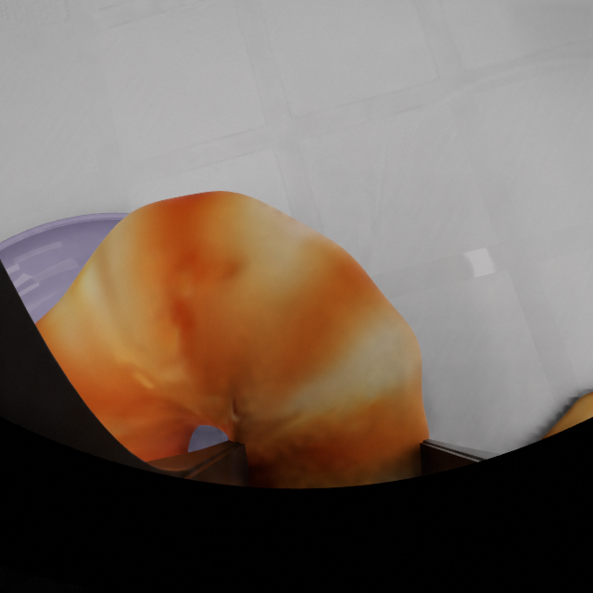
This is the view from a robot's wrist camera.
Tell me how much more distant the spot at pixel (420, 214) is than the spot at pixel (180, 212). 11.9 cm.
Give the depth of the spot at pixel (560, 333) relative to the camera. 21.2 cm.
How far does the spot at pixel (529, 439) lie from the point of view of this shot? 20.5 cm.
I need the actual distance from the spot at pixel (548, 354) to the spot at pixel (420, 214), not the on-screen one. 8.3 cm.
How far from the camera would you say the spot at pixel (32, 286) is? 22.2 cm.
